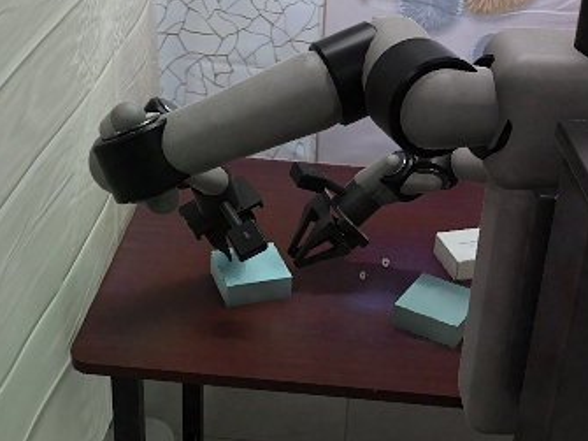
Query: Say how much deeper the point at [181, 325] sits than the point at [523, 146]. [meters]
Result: about 0.50 meters
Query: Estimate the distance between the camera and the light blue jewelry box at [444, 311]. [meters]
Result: about 1.43 meters
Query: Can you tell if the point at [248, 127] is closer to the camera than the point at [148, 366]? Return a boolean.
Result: true
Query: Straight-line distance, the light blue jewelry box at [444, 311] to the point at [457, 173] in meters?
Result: about 0.19 meters
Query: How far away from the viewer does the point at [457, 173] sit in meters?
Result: about 1.42 meters
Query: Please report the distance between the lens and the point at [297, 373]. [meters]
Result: about 1.37 meters
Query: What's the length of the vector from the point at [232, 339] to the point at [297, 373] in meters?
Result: about 0.11 meters
